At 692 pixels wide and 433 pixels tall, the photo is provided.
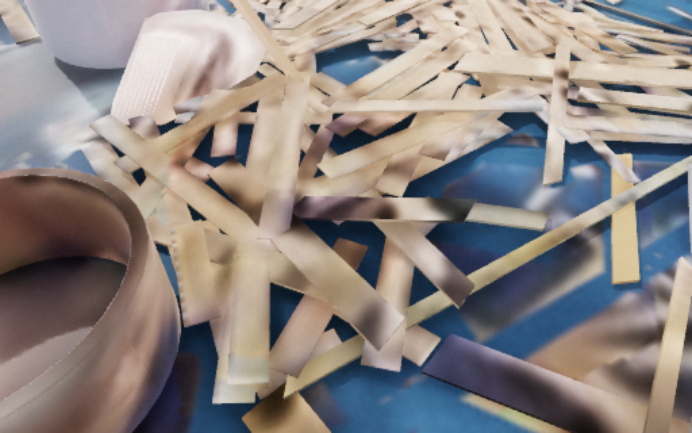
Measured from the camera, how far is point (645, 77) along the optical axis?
0.536ft

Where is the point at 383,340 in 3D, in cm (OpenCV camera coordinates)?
(0.7, 2.3, 9.4)

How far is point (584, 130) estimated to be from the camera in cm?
15.0

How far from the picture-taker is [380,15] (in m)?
0.190

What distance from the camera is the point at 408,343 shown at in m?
0.098

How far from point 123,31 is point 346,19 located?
3.41 inches

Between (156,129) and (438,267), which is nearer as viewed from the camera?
(438,267)

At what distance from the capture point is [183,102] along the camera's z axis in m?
0.158

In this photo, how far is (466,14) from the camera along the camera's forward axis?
205mm

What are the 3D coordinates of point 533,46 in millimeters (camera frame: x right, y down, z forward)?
(65, -59, 174)

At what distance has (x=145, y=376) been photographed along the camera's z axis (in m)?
0.085

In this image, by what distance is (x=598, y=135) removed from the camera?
0.482 ft

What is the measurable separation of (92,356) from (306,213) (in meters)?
0.061

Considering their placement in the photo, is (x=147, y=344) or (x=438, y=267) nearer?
(x=147, y=344)

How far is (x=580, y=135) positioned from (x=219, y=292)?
108 mm

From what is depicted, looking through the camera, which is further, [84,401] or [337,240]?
[337,240]

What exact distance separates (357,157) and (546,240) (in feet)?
0.170
